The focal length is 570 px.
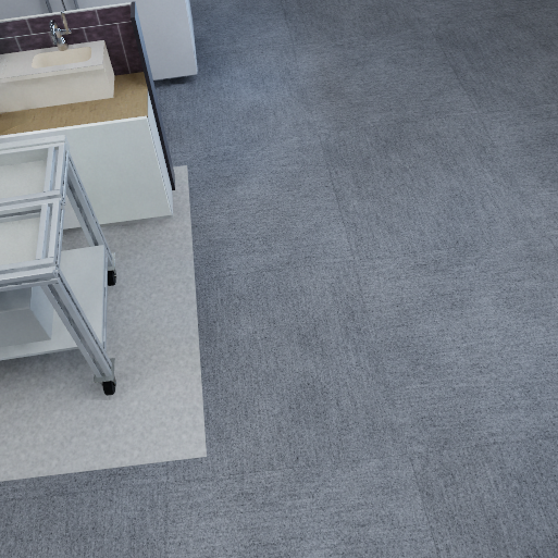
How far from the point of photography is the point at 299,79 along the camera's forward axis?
2.342 meters

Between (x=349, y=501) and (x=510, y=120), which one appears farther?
(x=510, y=120)

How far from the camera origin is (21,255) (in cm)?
118.9

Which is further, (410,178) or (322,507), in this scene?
(410,178)

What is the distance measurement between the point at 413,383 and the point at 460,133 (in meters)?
1.024

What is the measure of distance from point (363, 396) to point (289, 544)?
1.346 feet

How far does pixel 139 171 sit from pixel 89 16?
0.457 meters

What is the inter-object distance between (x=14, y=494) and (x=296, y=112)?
1.618 m

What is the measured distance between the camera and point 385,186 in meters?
1.985

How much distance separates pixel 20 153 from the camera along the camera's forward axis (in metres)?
1.328

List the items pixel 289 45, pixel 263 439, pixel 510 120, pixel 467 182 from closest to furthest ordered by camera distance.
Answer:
pixel 263 439
pixel 467 182
pixel 510 120
pixel 289 45

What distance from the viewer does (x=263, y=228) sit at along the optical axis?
1.889 m

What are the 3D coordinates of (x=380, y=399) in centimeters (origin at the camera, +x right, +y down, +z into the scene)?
(26.0, 31.3, 155.0)

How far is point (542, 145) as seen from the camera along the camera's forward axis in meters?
2.079

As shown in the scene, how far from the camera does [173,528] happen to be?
137.1cm

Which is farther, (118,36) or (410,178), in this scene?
(410,178)

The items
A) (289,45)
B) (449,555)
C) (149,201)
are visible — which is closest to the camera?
(449,555)

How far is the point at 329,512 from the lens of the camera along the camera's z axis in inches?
54.81

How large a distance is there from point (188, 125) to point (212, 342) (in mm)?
972

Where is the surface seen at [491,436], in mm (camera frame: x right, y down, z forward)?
(517, 385, 1494)

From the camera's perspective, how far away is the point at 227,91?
2.313 meters

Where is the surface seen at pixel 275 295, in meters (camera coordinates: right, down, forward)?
(-0.013, 0.047, 1.739)

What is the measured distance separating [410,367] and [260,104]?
3.995 ft
